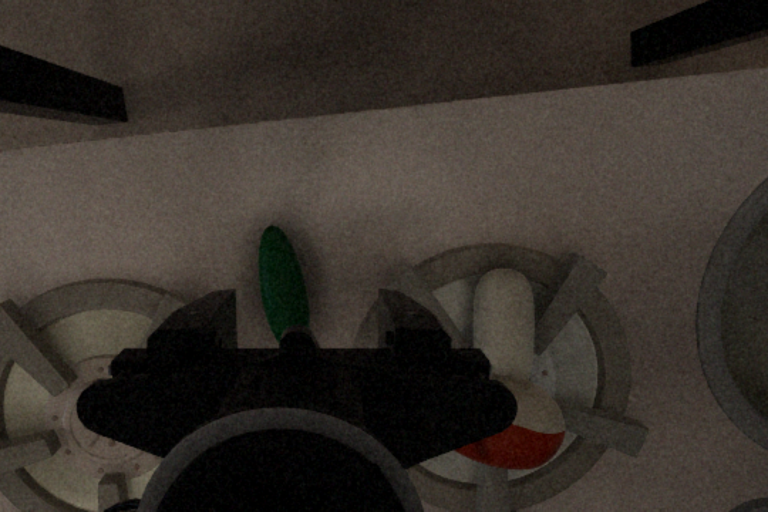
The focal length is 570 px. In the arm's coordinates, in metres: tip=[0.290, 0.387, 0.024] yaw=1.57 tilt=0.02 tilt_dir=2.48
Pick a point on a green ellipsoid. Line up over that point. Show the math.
Green ellipsoid: pixel (276, 248)
Spot straight below the gripper: (310, 286)
Offset right in the image ≈ -0.013 m
Offset up in the image ≈ 0.020 m
Image right, in the arm's axes = (cos(yaw), sin(yaw)) = (cos(1.57), sin(1.57)) = (0.001, 1.000)
Image up, in the arm's axes = (-sin(yaw), cos(yaw)) = (-1.000, 0.001)
Move = offset right × image right + offset up × image up = -0.013 × (0.001, 1.000) + 0.020 × (-1.000, 0.001) = (-0.020, -0.013) m
Goal = tip + move = (0.290, 0.387) + (-0.020, -0.013) = (0.270, 0.374) m
Distance to move = √((-0.020)² + (-0.013)²) = 0.024 m
Already lined up (within 0.02 m)? 0.024 ≥ 0.02, so no
